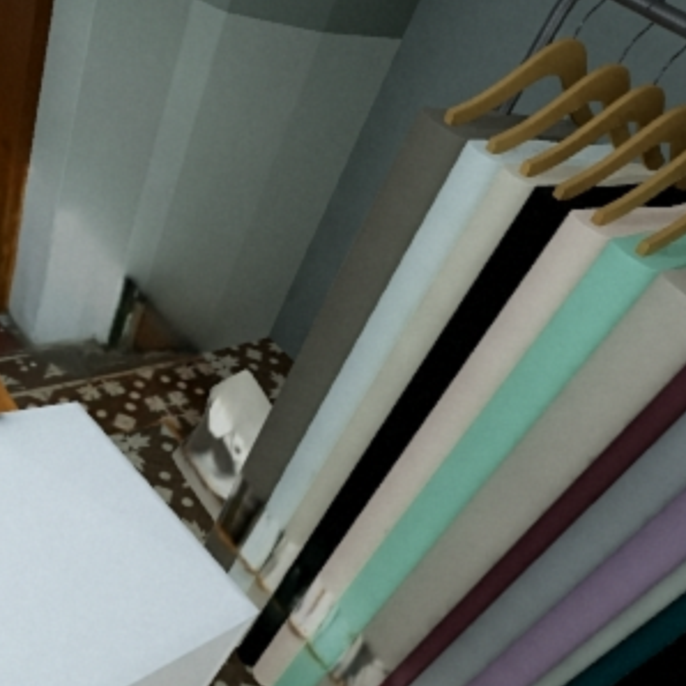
Is it pixel (636, 5) or pixel (111, 599) that's farther from the camera?
Answer: Probably pixel (636, 5).
Is it pixel (622, 139) or pixel (97, 530) that's farther from the camera?
Answer: Probably pixel (622, 139).
Tell me how far it is between pixel (111, 599) and pixel (622, 139). A rough figure will do.
Answer: The distance is about 46 inches.
Estimate the true distance between pixel (636, 5) and pixel (97, 530). A rough figure will do.
Answer: Around 40 inches, point to point.
